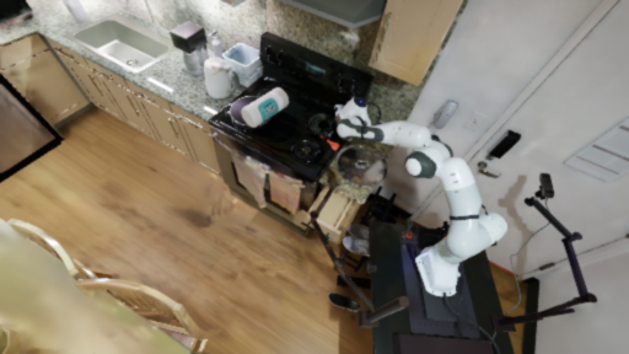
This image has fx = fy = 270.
Pixel (182, 247) or the striped dish towel @ (253, 169), which one's closer?
A: the striped dish towel @ (253, 169)
B: pixel (182, 247)
Answer: A
Which would the camera see as farther away: the white kettle @ (218, 66) or pixel (343, 12)?
A: pixel (343, 12)
B: the white kettle @ (218, 66)
Answer: B
camera-to-pixel (248, 6) minus camera-to-pixel (466, 189)?
A: 2.4 ft
B: 5.0 ft
C: 10.2 ft
D: 21.1 ft
Answer: A
which one is more distant pixel (421, 326) or pixel (241, 27)
A: pixel (241, 27)
B: pixel (421, 326)
Answer: A
Estimate depth: pixel (193, 37).
A: 2.9 ft
B: 5.8 ft
Answer: B
